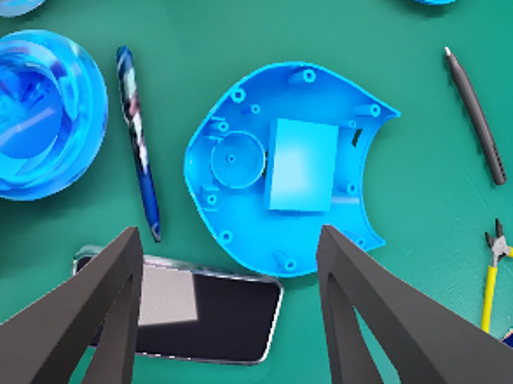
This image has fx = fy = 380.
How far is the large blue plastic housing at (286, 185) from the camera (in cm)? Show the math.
Actual size ≈ 13.7 cm
Edge pixels: (275, 275), (301, 63)
Size in pixels = √((301 - 275)² + (275 - 63)²) = 214 px
Depth = focal length × actual size / size in pixels = 380 × 13.7 / 214 = 24.3 cm
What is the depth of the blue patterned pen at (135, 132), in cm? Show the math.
Actual size ≈ 14.0 cm
Edge pixels: (121, 47), (154, 240)
Size in pixels = √((154 - 121)² + (240 - 47)²) = 196 px
Depth = focal length × actual size / size in pixels = 380 × 14.0 / 196 = 27.1 cm
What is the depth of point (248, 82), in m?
0.227
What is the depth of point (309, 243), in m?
0.262
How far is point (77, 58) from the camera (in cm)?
19.9
